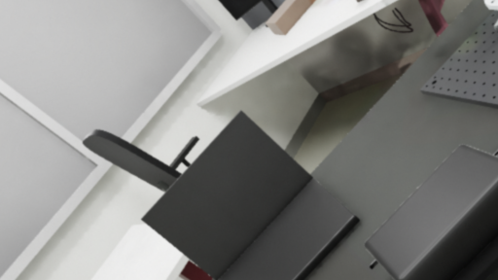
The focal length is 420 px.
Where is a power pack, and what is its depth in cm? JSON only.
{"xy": [421, 249], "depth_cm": 50.3}
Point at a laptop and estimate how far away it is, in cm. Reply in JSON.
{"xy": [204, 215], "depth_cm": 97.1}
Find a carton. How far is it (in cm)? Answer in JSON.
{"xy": [296, 3], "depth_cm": 216.4}
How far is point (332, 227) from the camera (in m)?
0.797
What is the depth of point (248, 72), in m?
2.192
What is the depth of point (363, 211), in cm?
79.4
